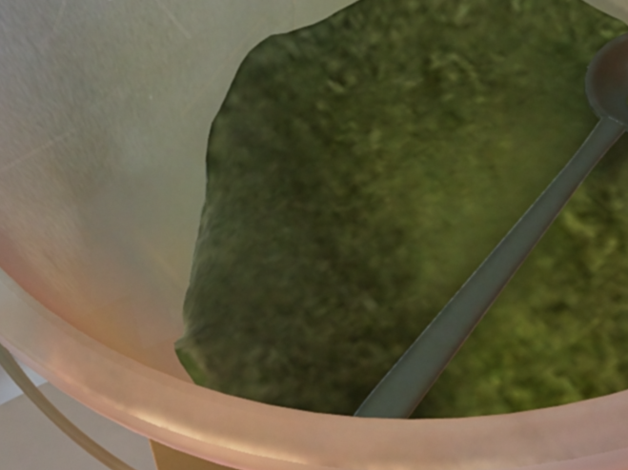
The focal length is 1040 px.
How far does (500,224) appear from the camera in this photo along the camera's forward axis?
346mm

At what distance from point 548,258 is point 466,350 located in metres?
0.044

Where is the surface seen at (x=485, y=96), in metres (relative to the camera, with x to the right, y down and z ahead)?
(0.064, -0.051, 0.383)

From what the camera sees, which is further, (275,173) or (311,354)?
(275,173)

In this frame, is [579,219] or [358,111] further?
[358,111]

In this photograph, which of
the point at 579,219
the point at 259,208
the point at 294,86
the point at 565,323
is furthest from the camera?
the point at 294,86

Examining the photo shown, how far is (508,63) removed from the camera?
15.33 inches

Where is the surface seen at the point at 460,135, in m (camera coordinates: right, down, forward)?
(0.053, -0.036, 0.373)

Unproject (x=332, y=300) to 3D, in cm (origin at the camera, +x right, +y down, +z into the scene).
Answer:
(0.6, 2.1, 33.9)

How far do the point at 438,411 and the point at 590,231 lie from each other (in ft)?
0.266

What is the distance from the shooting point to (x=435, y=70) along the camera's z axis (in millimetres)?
394

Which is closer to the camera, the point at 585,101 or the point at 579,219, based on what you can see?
the point at 579,219

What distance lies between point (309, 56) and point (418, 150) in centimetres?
6.3

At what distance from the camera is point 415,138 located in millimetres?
376

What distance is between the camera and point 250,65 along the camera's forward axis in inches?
15.47

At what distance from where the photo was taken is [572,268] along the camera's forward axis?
33.0 cm

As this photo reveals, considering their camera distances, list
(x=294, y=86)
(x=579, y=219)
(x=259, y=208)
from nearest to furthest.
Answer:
(x=579, y=219)
(x=259, y=208)
(x=294, y=86)

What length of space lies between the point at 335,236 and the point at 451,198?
42 millimetres

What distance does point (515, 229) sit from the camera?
1.040 ft

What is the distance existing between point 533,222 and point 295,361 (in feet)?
0.280

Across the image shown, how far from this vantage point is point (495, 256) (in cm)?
30.9

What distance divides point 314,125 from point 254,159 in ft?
0.085

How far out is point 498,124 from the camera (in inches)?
14.69
